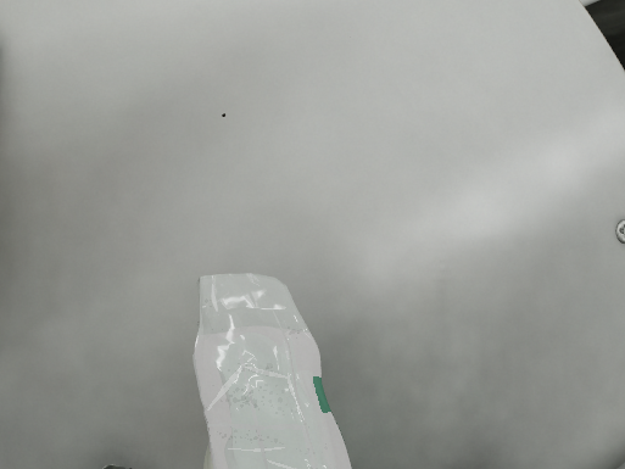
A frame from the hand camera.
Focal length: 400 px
(1) How far into the scene is point [101, 295], counting from the camera?
Solution: 97 millimeters
(2) I want to know how far point [168, 468] is from the camera.
Solution: 95 millimeters
(3) Please compute the straight-line distance between point [101, 295] and point [279, 110].
Solution: 67 millimeters
(4) How far off is point [531, 308] from whoever took this picture?
Solution: 94 millimeters
(5) depth from camera for point [197, 465]
Solution: 95 millimeters
